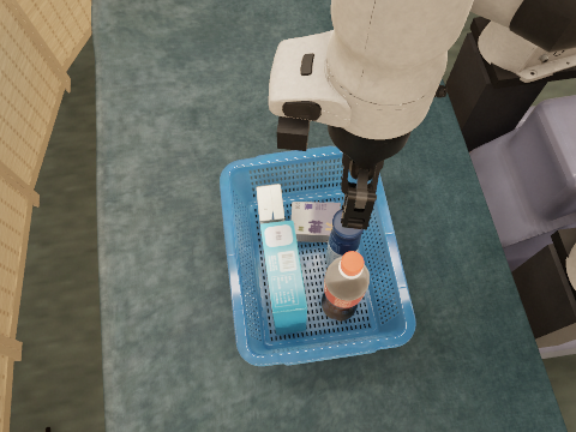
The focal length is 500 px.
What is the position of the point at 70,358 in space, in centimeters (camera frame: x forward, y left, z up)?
(153.4, 67.9, -44.3)

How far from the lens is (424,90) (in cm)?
35.3

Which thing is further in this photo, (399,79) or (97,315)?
(97,315)

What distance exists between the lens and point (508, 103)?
3.711 ft

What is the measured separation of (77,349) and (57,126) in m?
0.864

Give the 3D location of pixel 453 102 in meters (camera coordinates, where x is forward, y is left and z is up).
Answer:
(1.235, -0.404, 0.278)

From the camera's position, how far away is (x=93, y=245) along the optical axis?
168.6 centimetres

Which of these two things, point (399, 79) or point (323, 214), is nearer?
point (399, 79)

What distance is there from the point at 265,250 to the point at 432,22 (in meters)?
0.483

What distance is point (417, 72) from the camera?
1.094 feet

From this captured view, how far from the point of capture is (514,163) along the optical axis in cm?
111.8

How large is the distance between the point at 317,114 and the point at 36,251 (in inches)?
61.97

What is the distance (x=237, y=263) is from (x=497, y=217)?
655mm

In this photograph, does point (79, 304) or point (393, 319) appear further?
point (79, 304)

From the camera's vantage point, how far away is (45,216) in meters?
1.732

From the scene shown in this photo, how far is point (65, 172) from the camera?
5.917 feet

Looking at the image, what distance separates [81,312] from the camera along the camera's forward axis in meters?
1.592
